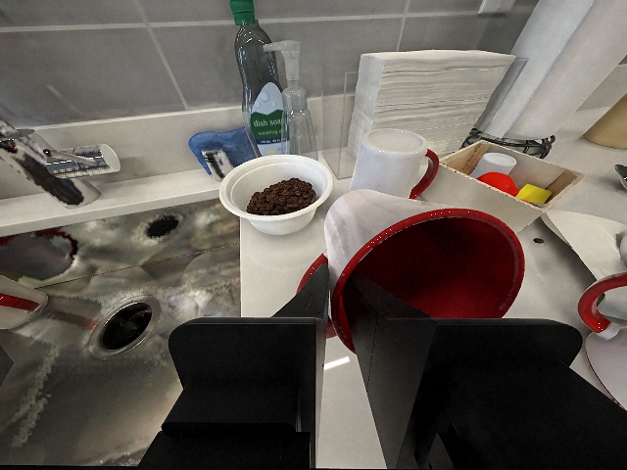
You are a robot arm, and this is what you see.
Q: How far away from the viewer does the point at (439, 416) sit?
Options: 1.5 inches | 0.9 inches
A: 1.5 inches
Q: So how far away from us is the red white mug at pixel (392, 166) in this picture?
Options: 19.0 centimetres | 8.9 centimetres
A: 19.0 centimetres
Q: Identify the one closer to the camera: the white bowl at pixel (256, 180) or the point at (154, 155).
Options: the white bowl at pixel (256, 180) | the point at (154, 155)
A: the white bowl at pixel (256, 180)
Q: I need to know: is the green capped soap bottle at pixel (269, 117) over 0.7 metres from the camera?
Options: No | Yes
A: No
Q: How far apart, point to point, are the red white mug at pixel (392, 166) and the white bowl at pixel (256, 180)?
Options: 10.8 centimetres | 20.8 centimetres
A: 20.8 centimetres
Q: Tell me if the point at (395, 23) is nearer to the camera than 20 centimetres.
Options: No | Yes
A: No
